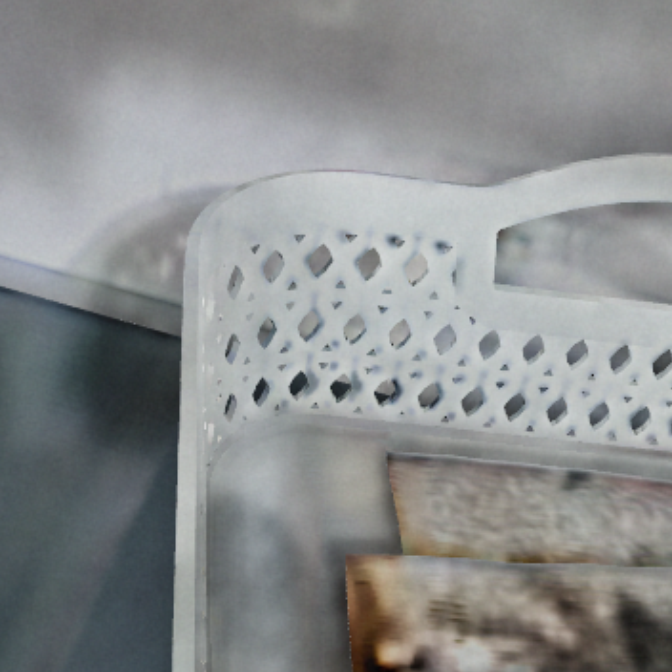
- Range to the surface at (287, 508)?
A) 36.4 centimetres
B) 52.6 centimetres
C) 25.2 centimetres
D) 76.1 centimetres
- C) 25.2 centimetres
- I need to know: is the surface at (464, 462) nearer the camera than the surface at (520, 585) is?
A) Yes
B) No
- B) No
- What's the z-distance of the surface at (417, 390) from the camera?
A) 9.9 centimetres
B) 28.1 centimetres
C) 16.7 centimetres
- B) 28.1 centimetres
- farther from camera: the surface at (441, 617) than the surface at (590, 188)?
A) Yes
B) No
- B) No
- Could you work out the distance between the surface at (464, 462) and the surface at (417, 390)?
A) 4.2 centimetres
B) 2.4 centimetres
- B) 2.4 centimetres
- The surface at (310, 216) — depth?
A) 25.4 centimetres
B) 13.5 centimetres
- A) 25.4 centimetres
- I'm wondering how far the surface at (520, 585) is from the surface at (590, 188).
A) 28.1 centimetres
B) 10.0 centimetres
C) 5.9 centimetres
D) 16.7 centimetres
- B) 10.0 centimetres
